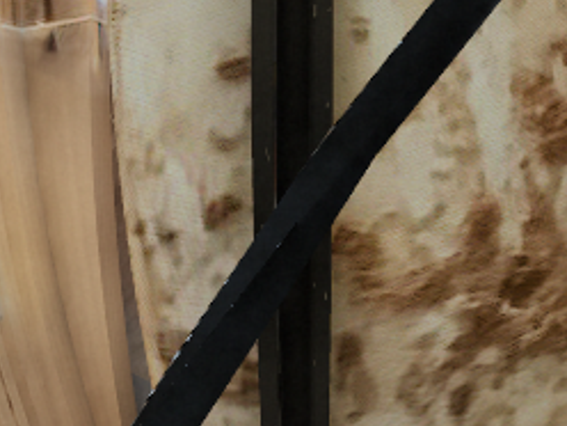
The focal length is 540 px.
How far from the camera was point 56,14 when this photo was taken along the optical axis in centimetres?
79.3

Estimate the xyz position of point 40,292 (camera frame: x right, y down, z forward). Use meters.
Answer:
(-0.387, 0.124, 0.794)

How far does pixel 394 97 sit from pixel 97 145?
86.5 centimetres

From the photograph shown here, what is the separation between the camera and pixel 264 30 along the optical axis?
180 mm

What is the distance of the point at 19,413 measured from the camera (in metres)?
0.746

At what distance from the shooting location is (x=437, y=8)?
50 millimetres

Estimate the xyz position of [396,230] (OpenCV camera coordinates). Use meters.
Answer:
(0.047, 0.007, 0.223)

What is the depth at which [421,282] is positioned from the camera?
0.747ft

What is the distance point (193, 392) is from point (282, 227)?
1.8 cm

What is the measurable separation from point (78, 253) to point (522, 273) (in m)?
0.774

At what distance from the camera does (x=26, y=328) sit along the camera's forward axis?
789 mm

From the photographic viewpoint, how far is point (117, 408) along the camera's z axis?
90.1 centimetres

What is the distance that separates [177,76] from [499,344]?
0.611ft

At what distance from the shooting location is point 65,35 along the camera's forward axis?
2.617 feet

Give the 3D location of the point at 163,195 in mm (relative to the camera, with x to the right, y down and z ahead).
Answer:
(-51, -7, 225)

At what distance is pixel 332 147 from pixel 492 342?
8.44 inches

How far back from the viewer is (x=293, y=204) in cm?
5.1

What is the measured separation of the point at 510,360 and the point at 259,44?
7.13 inches
